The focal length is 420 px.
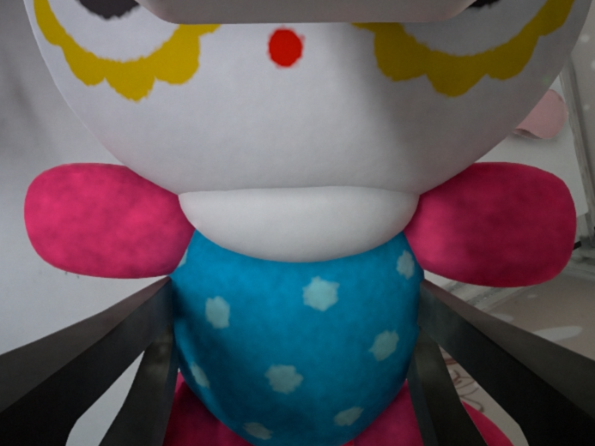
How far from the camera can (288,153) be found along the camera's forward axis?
7.3cm

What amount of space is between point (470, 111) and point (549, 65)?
0.058 ft

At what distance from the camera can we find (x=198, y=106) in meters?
0.07

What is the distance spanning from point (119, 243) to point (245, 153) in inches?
1.60

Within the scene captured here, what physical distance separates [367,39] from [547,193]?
0.05 metres

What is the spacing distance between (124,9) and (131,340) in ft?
0.19

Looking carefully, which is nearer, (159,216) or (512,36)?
(512,36)

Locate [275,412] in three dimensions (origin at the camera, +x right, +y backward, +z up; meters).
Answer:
(-0.005, -0.097, -0.045)

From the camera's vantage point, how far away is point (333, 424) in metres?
0.10

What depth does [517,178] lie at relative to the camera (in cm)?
9.1

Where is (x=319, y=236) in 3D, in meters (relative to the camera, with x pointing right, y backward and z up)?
(0.004, -0.082, -0.003)

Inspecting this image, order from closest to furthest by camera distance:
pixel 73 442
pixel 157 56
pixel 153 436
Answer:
pixel 157 56
pixel 153 436
pixel 73 442

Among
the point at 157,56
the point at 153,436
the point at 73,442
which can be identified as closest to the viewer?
the point at 157,56

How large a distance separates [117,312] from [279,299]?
3.2 cm

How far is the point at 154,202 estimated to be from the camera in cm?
9.5

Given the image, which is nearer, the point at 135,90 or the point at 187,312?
the point at 135,90

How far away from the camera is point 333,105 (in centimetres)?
6.7

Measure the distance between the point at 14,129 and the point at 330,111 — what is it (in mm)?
318

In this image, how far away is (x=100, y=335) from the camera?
6.7 centimetres

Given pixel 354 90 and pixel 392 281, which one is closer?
pixel 354 90

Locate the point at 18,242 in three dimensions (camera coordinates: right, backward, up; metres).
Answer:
(-0.210, -0.307, -0.015)

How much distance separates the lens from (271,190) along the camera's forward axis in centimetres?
8.0

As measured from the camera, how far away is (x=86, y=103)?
3.11 inches
